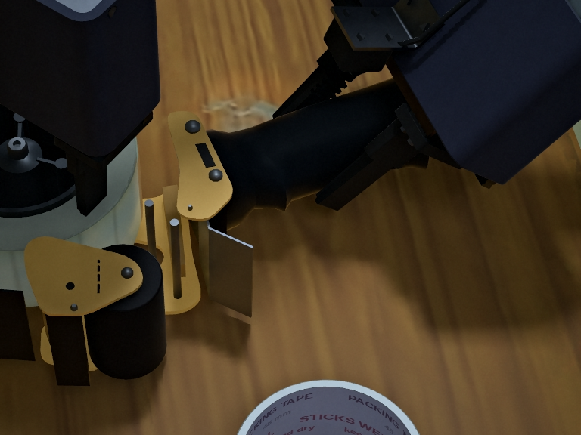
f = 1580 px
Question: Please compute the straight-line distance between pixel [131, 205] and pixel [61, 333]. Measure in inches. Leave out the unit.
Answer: 3.4

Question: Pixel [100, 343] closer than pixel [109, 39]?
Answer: no

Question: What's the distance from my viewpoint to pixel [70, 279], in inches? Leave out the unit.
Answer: 27.4

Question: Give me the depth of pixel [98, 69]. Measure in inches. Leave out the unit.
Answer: 24.2

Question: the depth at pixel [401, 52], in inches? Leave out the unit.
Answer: 29.1

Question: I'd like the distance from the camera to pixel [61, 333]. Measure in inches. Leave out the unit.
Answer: 27.5

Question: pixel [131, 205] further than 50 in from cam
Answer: no

